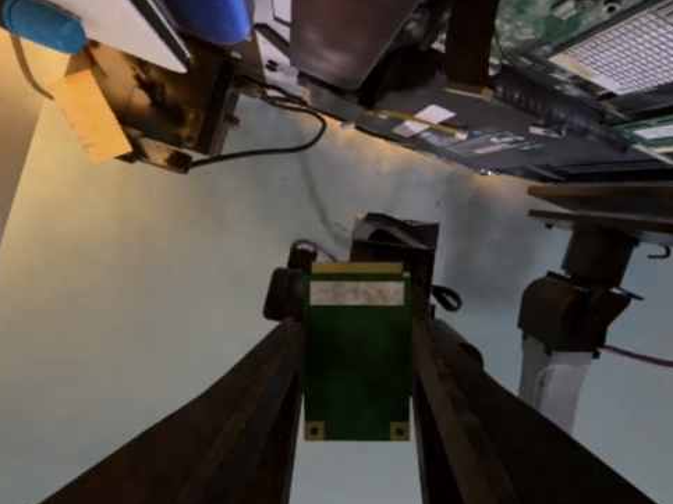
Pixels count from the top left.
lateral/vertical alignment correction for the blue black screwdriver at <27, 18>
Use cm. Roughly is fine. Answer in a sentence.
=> You'd go 14 centimeters to the left and 8 centimeters up.
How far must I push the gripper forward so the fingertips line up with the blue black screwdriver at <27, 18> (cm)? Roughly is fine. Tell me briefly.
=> About 10 centimeters.
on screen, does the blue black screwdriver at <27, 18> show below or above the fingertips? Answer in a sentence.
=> The blue black screwdriver at <27, 18> appears above the fingertips in the camera image.
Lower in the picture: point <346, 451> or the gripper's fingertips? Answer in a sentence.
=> In the picture, point <346, 451> appears lower than the gripper's fingertips.
